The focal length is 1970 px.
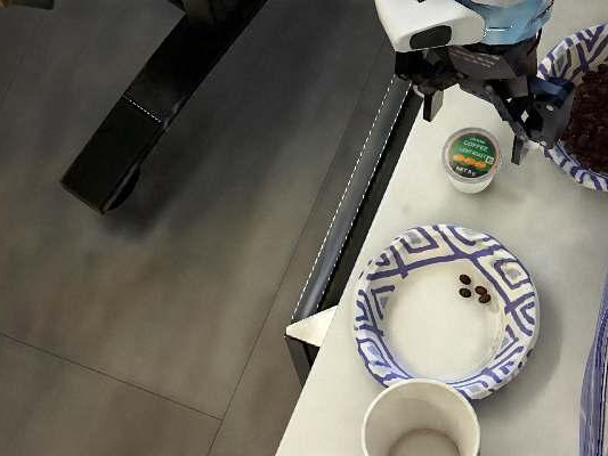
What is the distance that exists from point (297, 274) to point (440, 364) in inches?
37.31

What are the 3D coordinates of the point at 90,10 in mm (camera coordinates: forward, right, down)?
(2713, -295, -300)

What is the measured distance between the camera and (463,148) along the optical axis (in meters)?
1.638

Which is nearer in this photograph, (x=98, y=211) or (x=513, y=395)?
(x=513, y=395)

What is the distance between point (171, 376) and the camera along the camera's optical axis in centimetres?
253.5

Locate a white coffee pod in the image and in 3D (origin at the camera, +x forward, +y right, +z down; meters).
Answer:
(465, 146), at (1.638, 0.135, -0.068)

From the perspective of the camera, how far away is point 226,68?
2.667 m

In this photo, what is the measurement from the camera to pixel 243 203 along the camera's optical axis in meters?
2.603

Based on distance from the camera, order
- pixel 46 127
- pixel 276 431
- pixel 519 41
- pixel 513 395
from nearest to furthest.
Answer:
pixel 519 41 → pixel 513 395 → pixel 276 431 → pixel 46 127

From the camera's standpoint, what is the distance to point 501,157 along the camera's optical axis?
5.361 ft

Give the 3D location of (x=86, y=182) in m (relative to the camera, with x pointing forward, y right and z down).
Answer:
(2.498, -0.277, -0.057)

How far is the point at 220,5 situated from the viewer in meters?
2.435

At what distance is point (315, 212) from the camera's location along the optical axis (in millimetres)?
2591

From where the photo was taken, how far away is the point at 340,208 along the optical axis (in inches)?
68.28

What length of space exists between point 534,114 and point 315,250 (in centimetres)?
103.9

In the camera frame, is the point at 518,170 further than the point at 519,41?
Yes

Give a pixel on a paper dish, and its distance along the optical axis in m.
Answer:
(407,277), 1.648 m

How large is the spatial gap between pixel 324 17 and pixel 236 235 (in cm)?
33.1

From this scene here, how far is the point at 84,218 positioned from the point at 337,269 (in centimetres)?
93.9
